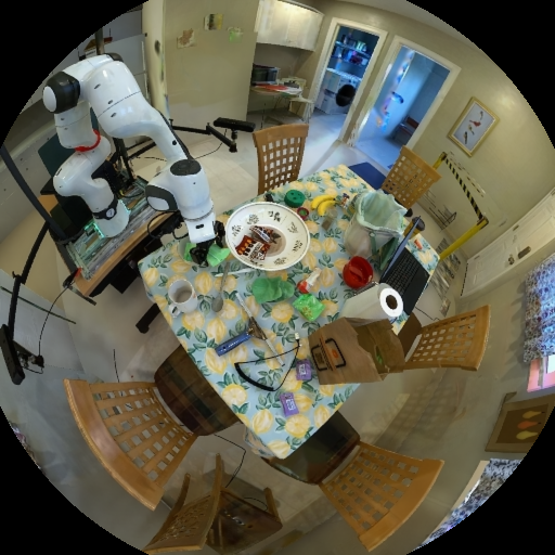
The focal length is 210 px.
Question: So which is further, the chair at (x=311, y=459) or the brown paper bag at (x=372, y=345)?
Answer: The chair.

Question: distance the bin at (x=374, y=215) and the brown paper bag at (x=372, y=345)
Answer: 62.4 cm.

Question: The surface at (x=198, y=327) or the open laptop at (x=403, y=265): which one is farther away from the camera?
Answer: The open laptop at (x=403, y=265).

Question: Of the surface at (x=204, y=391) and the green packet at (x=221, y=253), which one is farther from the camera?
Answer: The surface at (x=204, y=391).

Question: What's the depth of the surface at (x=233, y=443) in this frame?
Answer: 104.7 cm.

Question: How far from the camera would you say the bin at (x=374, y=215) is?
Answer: 89.1 cm.

